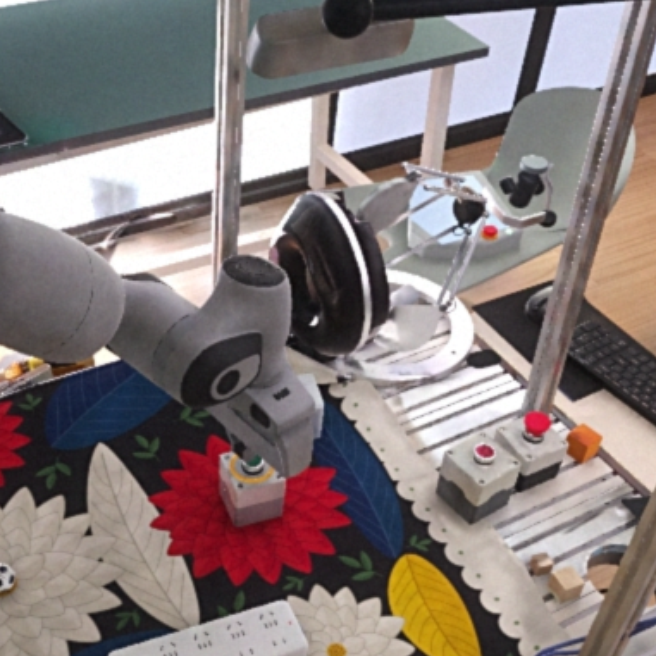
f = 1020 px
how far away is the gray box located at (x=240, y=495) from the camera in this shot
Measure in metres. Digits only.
1.29
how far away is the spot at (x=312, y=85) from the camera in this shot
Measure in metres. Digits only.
2.31
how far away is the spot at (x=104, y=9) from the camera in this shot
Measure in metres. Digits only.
2.54
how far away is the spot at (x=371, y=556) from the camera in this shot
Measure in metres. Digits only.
1.32
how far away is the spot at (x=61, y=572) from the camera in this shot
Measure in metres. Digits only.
1.25
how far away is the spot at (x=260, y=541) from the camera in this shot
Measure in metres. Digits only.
1.32
